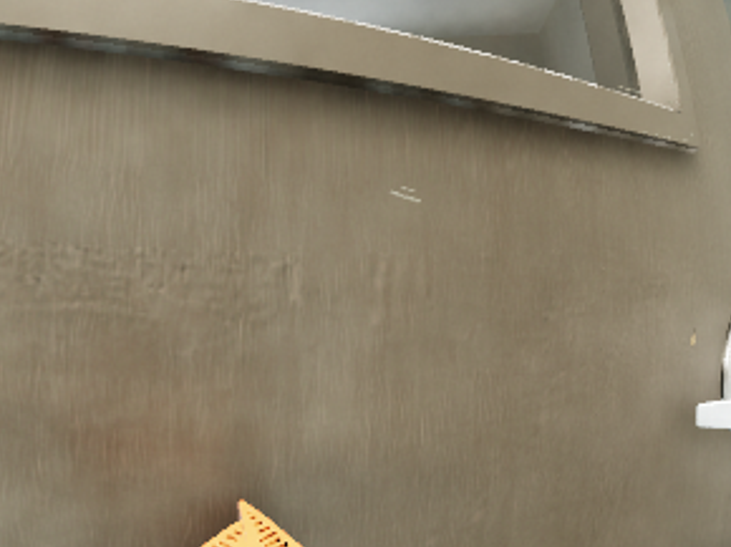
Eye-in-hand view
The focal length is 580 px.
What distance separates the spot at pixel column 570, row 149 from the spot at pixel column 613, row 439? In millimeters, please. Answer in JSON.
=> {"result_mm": 137}
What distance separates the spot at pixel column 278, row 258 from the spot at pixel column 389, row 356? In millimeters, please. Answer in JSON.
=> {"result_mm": 50}
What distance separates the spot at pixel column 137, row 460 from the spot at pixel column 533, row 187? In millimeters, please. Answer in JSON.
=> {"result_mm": 174}
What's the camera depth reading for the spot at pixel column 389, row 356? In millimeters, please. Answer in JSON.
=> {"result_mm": 186}
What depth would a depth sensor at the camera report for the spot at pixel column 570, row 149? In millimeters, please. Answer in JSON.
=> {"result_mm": 245}
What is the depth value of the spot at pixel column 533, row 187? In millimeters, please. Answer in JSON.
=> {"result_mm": 228}
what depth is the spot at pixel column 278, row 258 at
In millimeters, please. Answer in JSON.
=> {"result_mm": 166}
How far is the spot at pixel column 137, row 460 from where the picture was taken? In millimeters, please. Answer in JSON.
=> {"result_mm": 142}
